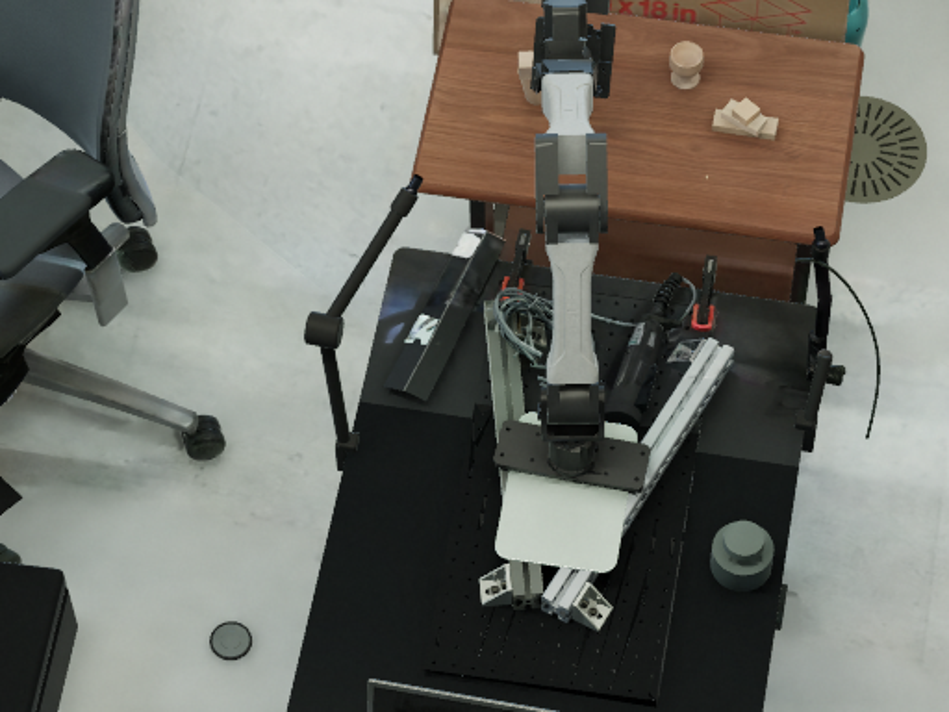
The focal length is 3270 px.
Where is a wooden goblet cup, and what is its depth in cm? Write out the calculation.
Pixel: (692, 62)
Edges: (685, 40), (685, 90)
Apparent size = 90 - 40 = 50 px
Actual size ≈ 7.2 cm
Depth = focal length * actual size / apparent size = 3270 * 7.2 / 50 = 470.9 cm
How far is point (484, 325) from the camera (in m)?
4.49
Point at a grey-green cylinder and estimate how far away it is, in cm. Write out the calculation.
Pixel: (731, 568)
Edges: (738, 591), (746, 521)
Apparent size = sqrt((746 - 738)^2 + (591 - 521)^2) = 70 px
Actual size ≈ 9.5 cm
Depth = focal length * actual size / apparent size = 3270 * 9.5 / 70 = 443.8 cm
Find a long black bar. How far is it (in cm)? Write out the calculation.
Pixel: (425, 360)
Edges: (426, 304), (465, 323)
Apparent size = sqrt((465 - 426)^2 + (323 - 304)^2) = 43 px
Actual size ≈ 6.2 cm
Depth = focal length * actual size / apparent size = 3270 * 6.2 / 43 = 471.5 cm
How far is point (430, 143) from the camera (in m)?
4.62
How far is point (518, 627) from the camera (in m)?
4.23
